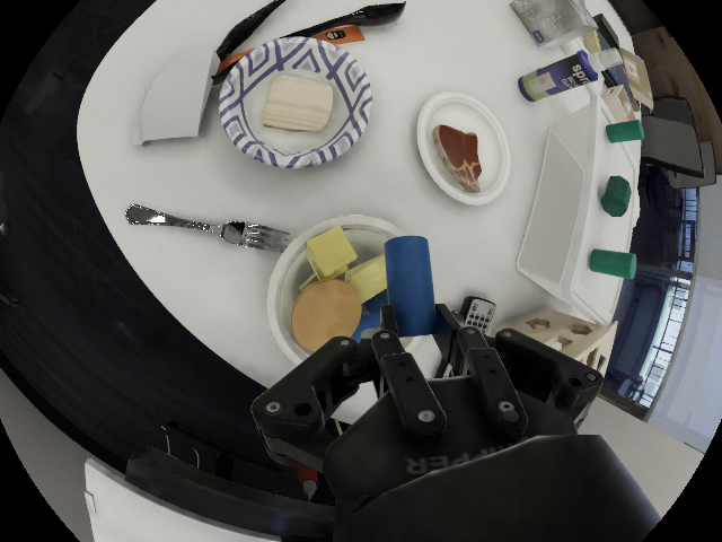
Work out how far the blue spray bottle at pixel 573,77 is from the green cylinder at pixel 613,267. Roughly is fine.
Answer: ~27 centimeters
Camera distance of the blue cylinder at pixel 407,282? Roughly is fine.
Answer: Roughly 15 centimeters.
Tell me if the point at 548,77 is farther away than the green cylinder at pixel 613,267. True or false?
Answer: true
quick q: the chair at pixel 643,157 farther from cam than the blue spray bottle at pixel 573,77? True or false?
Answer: true
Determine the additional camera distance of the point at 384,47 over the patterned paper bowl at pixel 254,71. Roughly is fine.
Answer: 5 centimeters more distance.
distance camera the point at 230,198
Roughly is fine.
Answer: Around 24 centimeters.
